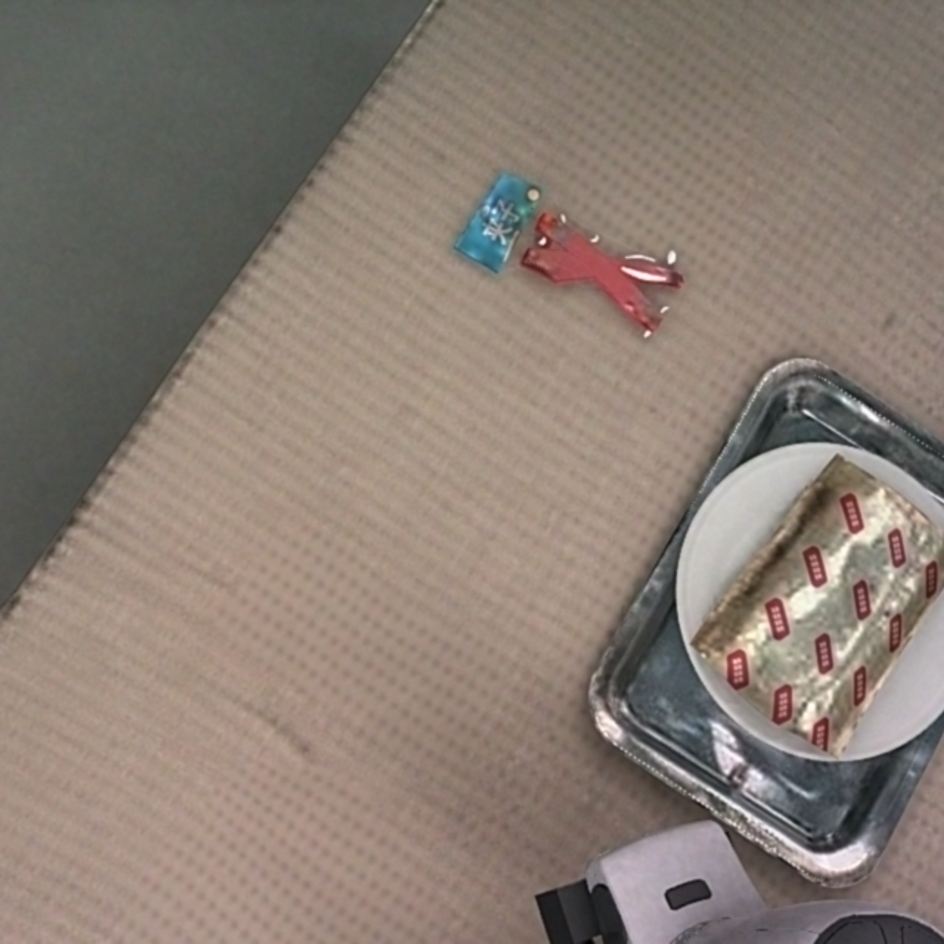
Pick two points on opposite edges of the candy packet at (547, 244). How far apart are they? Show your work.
Real span ≈ 12.8 cm
Edges: (478, 210), (675, 306)
Apparent span = sqrt((675 - 478)^2 + (306 - 210)^2) = 219 px
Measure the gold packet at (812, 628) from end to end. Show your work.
Real span ≈ 15.5 cm
Edges: (758, 711), (902, 495)
Apparent span = sqrt((902 - 758)^2 + (711 - 495)^2) = 260 px
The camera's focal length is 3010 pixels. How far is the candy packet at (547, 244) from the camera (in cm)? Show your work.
Depth = focal length * real span / apparent span = 3010 * 12.8 / 219 = 175.9 cm
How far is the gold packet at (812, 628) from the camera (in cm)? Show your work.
Depth = focal length * real span / apparent span = 3010 * 15.5 / 260 = 179.4 cm
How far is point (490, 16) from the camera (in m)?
1.768
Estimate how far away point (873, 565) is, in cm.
171.1
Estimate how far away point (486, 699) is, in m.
1.685
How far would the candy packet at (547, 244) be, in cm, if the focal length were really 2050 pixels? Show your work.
Depth = focal length * real span / apparent span = 2050 * 12.8 / 219 = 119.8 cm
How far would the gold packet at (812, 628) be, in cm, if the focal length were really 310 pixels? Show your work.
Depth = focal length * real span / apparent span = 310 * 15.5 / 260 = 18.5 cm
